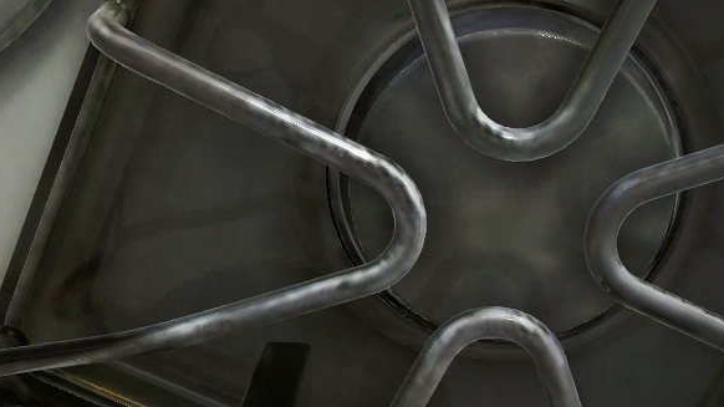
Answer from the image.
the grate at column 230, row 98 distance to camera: 21 cm
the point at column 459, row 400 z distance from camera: 29 cm
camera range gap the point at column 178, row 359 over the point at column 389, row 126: 6 cm
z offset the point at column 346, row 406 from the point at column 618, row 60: 9 cm
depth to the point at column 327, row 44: 26 cm
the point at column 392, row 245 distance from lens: 22 cm
